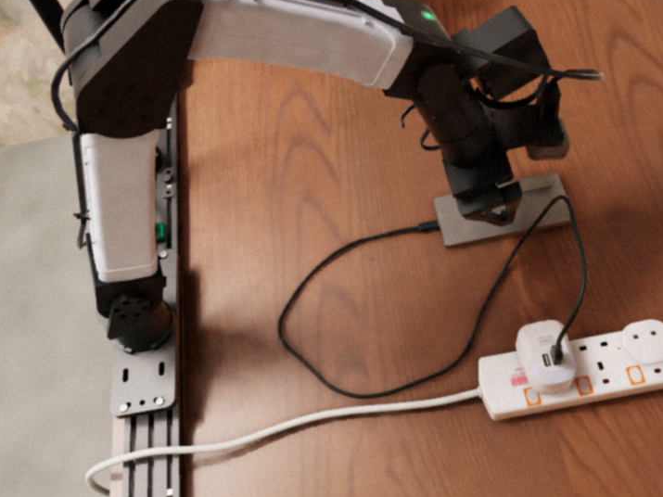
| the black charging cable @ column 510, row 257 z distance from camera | 808 mm |
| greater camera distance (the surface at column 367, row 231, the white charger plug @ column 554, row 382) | The surface at column 367, row 231 |
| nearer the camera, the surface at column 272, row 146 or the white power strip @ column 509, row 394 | The white power strip @ column 509, row 394 |
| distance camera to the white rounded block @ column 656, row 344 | 711 mm |
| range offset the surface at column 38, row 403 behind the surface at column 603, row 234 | 856 mm |
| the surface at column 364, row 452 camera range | 739 mm |
